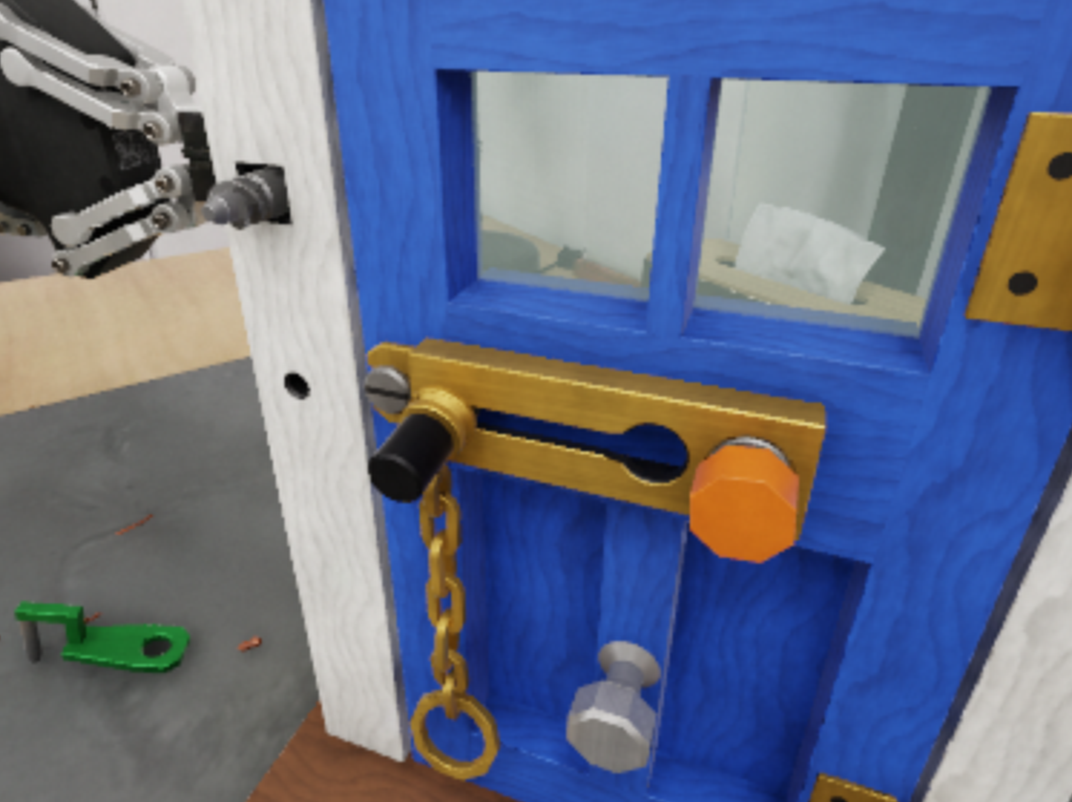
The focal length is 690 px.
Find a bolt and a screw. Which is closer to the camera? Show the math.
Bolt: at (254, 188), depth ≈ 17.0 cm
Screw: at (728, 495), depth ≈ 13.5 cm
Comparison: 13.5 < 17.0
Closer: screw
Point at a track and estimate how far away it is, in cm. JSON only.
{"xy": [682, 406], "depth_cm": 15.0}
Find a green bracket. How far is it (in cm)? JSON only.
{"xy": [107, 642], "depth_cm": 33.0}
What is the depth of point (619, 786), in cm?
23.1
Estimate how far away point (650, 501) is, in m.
0.164
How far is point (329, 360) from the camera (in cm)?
19.4
